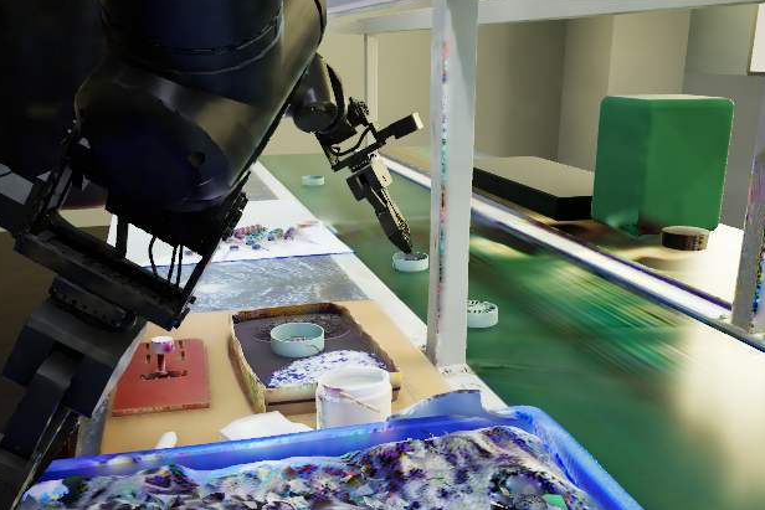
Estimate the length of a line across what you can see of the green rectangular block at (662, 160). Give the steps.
Actual span ≈ 27.8 cm
Opposite edges: (656, 235), (668, 94)
Apparent span = √((668 - 656)² + (235 - 94)²) = 142 px
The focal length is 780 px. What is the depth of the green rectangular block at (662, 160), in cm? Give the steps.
Distance = focal length · actual span / apparent span = 780 · 27.8 / 142 = 152.7 cm
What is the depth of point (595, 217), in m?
1.696
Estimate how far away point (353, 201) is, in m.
2.043
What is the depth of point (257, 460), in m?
0.615
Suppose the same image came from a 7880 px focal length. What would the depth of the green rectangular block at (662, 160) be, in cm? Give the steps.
Distance = focal length · actual span / apparent span = 7880 · 27.8 / 142 = 1542.7 cm
